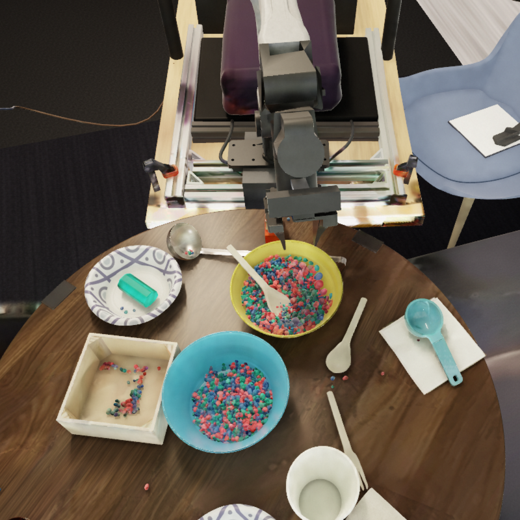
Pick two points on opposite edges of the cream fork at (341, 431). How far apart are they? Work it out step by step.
Real span ≈ 14.4 cm
Edge pixels: (326, 392), (363, 488)
Span in pixels = √((363 - 326)² + (488 - 392)²) = 103 px
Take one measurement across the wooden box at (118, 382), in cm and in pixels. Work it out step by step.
Real span ≈ 14.2 cm
Edge pixels: (112, 438), (124, 336)
Span in pixels = √((124 - 112)² + (438 - 336)²) = 103 px
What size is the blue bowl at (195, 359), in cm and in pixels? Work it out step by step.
Real span ≈ 17.5 cm
Edge pixels: (161, 391), (289, 391)
Span in pixels = 289 - 161 = 128 px
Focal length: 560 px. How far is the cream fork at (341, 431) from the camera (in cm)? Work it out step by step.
Depth = focal length · real span / span in pixels = 560 · 14.4 / 103 = 78.3 cm
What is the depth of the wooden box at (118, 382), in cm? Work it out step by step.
Depth = focal length · real span / span in pixels = 560 · 14.2 / 103 = 77.2 cm
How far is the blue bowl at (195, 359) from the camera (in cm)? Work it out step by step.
Depth = focal length · real span / span in pixels = 560 · 17.5 / 128 = 76.6 cm
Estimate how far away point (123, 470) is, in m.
0.770
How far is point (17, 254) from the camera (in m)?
2.180
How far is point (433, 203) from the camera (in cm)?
243.0
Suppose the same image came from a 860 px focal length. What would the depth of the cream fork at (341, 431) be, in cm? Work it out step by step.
Depth = focal length · real span / span in pixels = 860 · 14.4 / 103 = 120.2 cm
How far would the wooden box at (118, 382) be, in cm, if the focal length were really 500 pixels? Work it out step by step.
Depth = focal length · real span / span in pixels = 500 · 14.2 / 103 = 68.9 cm
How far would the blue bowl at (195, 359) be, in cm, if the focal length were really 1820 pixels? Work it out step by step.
Depth = focal length · real span / span in pixels = 1820 · 17.5 / 128 = 248.8 cm
